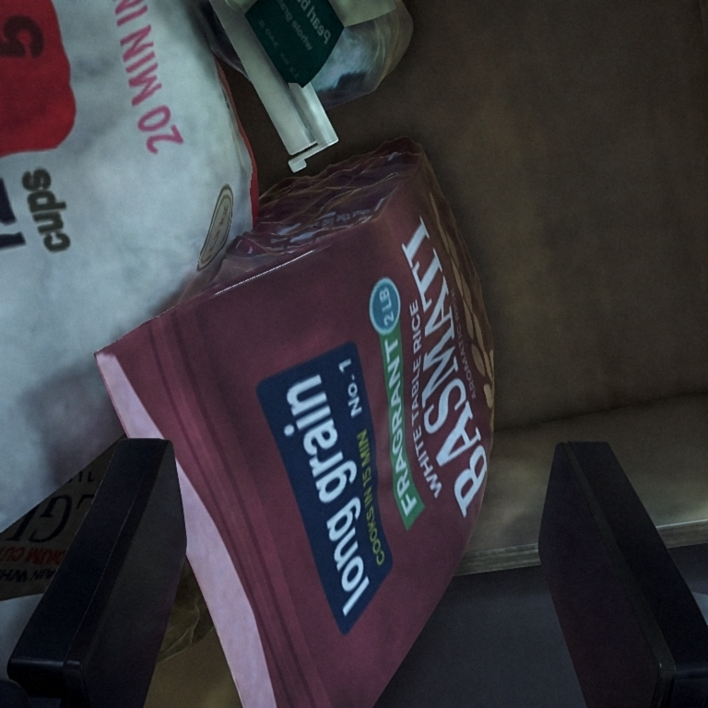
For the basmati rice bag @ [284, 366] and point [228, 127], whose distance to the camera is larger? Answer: Looking at the basmati rice bag @ [284, 366] and point [228, 127], the one further back is point [228, 127].
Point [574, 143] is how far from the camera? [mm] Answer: In camera coordinates, point [574, 143] has a depth of 289 mm.
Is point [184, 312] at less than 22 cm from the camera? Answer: Yes.
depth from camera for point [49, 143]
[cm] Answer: Point [49, 143] lies at roughly 16.4 cm from the camera.
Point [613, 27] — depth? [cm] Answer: From the viewpoint of this photo, point [613, 27] is 26.8 cm away.
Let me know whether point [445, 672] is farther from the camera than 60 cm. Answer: No.
